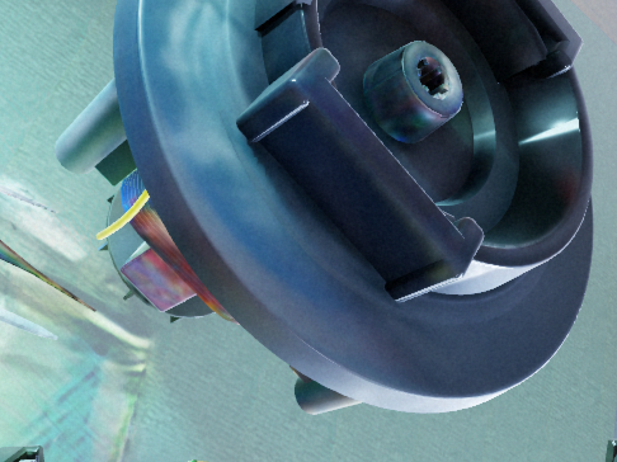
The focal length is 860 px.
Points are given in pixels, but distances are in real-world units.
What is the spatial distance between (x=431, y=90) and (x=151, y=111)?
0.095 meters

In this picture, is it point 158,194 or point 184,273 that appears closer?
point 158,194

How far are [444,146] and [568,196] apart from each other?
4.0 cm

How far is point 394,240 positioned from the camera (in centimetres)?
21.0

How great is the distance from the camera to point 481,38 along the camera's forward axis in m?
0.283

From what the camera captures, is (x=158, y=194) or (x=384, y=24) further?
(x=384, y=24)

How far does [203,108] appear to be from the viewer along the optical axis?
0.207m

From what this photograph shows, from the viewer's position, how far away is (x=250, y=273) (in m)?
0.200

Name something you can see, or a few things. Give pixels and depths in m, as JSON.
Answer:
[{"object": "black round motor housing", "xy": [425, 267], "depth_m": 0.211}]

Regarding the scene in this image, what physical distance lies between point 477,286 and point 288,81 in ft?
0.263

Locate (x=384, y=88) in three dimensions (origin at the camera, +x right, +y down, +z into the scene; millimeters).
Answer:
(22, -41, 246)

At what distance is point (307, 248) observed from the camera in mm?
211

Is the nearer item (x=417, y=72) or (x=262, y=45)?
(x=262, y=45)

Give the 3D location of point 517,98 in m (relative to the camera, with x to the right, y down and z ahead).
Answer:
(0.069, -0.044, 0.284)

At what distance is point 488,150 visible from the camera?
0.892 feet

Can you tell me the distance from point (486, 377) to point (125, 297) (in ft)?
0.525

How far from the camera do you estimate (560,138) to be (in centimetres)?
27.2

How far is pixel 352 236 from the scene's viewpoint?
0.710 feet
